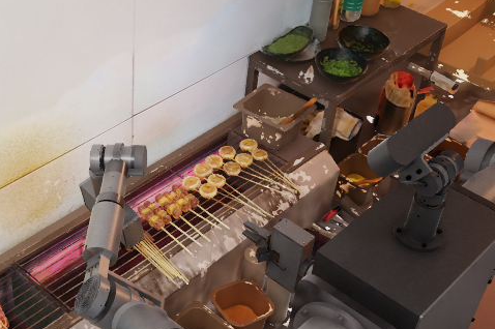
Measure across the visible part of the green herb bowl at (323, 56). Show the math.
True span ≈ 13.5 cm
Edges: (316, 65), (367, 65)
Apparent span = 367 - 316 = 51 px
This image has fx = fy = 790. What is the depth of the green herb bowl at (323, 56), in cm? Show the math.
Depth = focal length * true span / apparent span = 790 * 13.5 / 51 = 209.1 cm
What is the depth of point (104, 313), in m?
1.279
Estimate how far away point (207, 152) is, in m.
2.171
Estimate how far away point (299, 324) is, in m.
1.149
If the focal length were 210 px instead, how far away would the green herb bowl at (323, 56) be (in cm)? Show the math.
Depth = focal length * true span / apparent span = 210 * 13.5 / 51 = 55.6 cm
